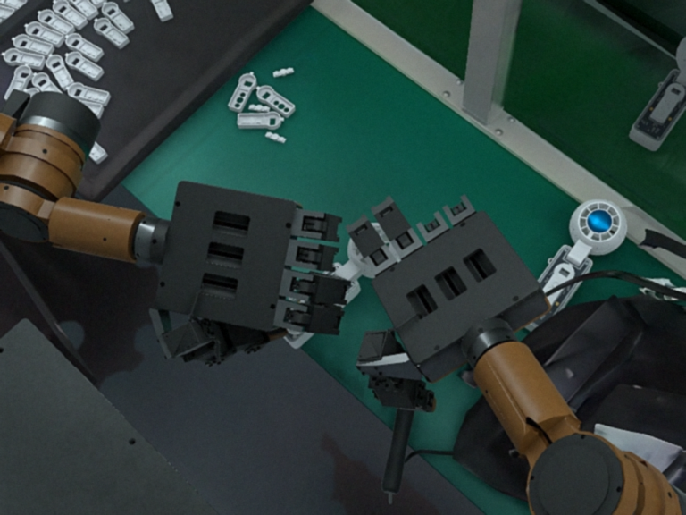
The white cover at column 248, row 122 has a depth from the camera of 1.137 meters.
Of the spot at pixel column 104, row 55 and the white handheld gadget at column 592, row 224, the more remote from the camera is the spot at pixel column 104, row 55.
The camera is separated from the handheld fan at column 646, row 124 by 1.095 meters.
